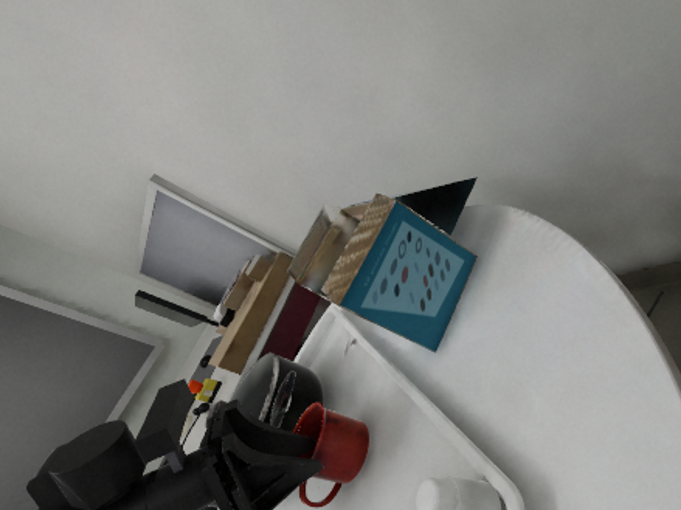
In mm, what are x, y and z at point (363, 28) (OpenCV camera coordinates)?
(62, -410, 611)

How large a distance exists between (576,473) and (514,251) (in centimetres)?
26.1

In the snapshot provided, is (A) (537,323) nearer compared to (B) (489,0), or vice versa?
(A) (537,323)

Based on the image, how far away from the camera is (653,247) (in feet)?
2.38

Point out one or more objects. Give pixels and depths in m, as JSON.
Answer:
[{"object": "long box", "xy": [269, 293], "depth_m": 1.513}, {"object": "small white bottle", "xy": [469, 509], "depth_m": 0.287}, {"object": "teal cardboard box", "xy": [356, 242], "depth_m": 0.440}]

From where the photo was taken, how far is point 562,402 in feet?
0.95

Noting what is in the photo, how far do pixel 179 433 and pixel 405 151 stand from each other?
673 millimetres

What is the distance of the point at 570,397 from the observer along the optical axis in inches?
11.15

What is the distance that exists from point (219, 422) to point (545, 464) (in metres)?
0.35

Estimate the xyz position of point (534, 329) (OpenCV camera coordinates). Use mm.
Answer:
(225, 81, 350)

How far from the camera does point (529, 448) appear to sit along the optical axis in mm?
300

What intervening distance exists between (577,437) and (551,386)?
50mm

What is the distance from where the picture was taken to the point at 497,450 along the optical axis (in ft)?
1.09

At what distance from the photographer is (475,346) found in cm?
42.2

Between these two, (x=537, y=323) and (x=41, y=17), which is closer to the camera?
(x=537, y=323)

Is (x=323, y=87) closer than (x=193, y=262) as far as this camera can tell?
Yes

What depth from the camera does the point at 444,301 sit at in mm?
487

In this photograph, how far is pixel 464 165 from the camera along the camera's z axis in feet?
2.55
